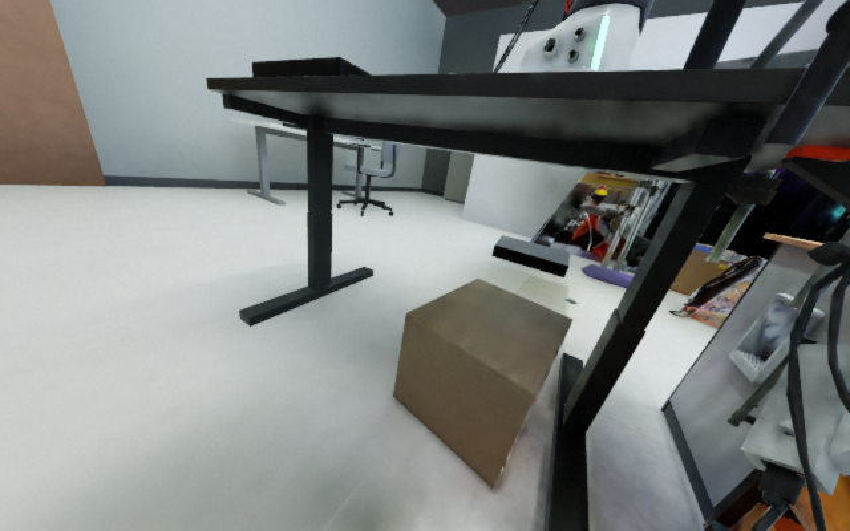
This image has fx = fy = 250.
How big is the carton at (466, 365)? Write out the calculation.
Real size ≈ 42.8 cm
Edges: (434, 435), (503, 289)
Size in pixels = √((503 − 434)² + (435 − 289)²) = 161 px
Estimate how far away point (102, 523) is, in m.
0.383
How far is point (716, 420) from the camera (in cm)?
56.8
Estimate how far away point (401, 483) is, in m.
0.494
